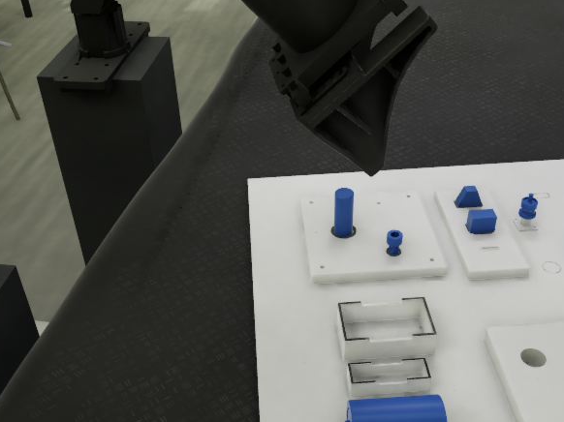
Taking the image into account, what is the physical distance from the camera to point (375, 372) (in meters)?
0.49

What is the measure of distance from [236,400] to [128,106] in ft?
1.77

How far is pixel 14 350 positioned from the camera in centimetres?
61.5

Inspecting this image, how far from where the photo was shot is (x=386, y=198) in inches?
25.38

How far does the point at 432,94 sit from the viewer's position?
0.84 meters

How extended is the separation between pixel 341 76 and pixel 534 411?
24.4 centimetres

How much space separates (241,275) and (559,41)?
61.7 centimetres

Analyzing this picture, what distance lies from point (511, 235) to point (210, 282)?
0.26 meters

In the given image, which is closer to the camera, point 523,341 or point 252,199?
point 523,341

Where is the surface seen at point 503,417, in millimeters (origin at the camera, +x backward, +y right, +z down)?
(-459, 145, 136)

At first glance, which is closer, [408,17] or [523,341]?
[408,17]

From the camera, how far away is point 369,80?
447 mm

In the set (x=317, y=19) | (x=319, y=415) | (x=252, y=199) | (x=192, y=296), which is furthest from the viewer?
(x=252, y=199)

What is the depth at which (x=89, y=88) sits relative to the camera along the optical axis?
0.88 meters

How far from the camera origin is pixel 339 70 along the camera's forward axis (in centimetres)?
43.7

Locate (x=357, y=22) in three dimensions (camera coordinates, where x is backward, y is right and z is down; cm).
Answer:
(-41.8, 4.5, -11.2)

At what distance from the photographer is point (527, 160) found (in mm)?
717
